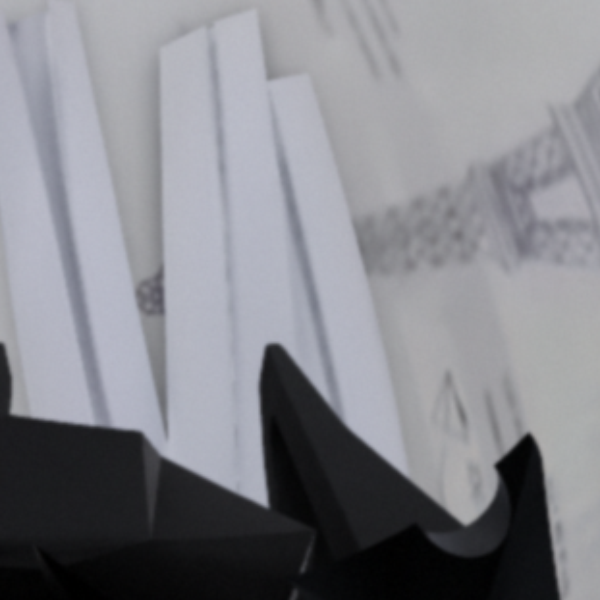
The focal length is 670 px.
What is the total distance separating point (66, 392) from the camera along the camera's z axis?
23.2 cm

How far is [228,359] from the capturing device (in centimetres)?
24.3

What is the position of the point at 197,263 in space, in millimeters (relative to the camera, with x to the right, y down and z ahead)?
(-38, -14, 247)

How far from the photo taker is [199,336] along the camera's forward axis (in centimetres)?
24.3

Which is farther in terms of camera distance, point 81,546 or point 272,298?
point 272,298

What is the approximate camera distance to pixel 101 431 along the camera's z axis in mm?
21

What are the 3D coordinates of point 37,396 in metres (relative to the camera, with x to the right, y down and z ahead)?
(-0.093, 0.037, 0.231)

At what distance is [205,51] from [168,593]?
0.27 metres

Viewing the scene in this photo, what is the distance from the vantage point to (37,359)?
0.23 m

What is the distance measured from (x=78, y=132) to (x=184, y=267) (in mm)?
69

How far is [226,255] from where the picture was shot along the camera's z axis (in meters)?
0.25

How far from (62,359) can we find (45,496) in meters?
0.23

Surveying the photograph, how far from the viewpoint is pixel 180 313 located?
9.58 inches

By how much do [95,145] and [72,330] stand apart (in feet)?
0.25

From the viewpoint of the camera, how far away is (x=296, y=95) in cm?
27.5

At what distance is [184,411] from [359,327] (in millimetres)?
74

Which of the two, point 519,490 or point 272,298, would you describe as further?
point 272,298

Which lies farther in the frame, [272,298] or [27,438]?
[272,298]

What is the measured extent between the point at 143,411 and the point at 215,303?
0.05 m

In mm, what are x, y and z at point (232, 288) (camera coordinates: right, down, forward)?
(-25, -4, 248)

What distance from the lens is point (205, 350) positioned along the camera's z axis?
24.2cm
